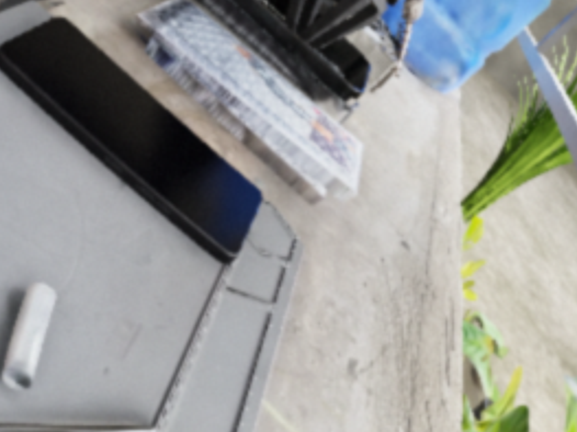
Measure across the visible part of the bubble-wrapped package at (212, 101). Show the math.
Actual size ≈ 15.6 cm
Opposite edges: (149, 44), (322, 200)
Size in the image = √((322 - 149)² + (200 - 44)²) = 233 px
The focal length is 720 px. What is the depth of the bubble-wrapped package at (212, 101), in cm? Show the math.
Depth = focal length × actual size / size in the image = 720 × 15.6 / 233 = 48.2 cm
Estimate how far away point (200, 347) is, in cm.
30.2
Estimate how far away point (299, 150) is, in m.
0.479
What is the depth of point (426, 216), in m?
0.644
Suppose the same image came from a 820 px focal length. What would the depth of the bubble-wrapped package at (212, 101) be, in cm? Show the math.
Depth = focal length × actual size / size in the image = 820 × 15.6 / 233 = 54.9 cm
